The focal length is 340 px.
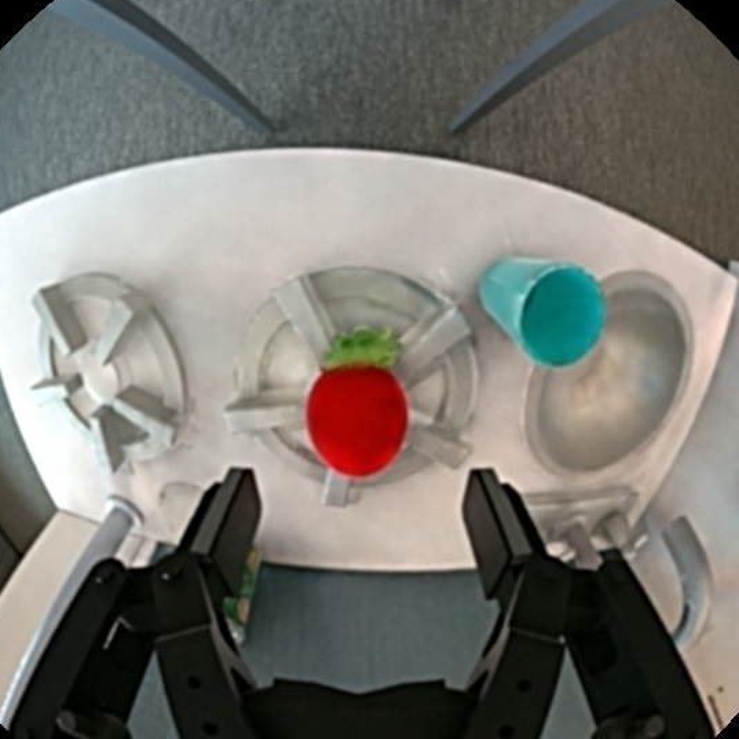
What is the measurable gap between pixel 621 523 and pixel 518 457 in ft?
0.45

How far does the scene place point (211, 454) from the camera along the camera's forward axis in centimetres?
20.1

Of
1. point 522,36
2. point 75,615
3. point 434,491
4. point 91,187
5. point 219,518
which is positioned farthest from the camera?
point 522,36

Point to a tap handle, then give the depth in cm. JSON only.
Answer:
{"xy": [615, 526], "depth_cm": 21.5}

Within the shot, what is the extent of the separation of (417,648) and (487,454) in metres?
0.17

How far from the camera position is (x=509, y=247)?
6.07 inches

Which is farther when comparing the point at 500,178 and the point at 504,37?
the point at 504,37

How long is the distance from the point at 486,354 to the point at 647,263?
124mm

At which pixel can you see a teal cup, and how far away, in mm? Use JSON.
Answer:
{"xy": [558, 332], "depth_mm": 136}

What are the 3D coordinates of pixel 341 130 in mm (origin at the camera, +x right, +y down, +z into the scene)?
(-49, -448, 530)

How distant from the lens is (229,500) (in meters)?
0.08

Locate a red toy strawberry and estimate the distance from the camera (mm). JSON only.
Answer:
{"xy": [365, 417], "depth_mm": 132}

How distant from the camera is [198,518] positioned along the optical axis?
0.267 feet

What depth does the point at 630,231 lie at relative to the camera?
0.15m

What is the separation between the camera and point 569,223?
0.486 feet

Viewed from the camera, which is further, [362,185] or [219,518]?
[362,185]

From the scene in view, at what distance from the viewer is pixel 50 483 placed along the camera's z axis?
0.22 m

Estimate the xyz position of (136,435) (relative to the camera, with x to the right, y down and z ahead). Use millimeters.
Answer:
(-160, 44, 194)

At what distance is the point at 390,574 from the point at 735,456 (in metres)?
0.32

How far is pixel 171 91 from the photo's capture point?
0.46m
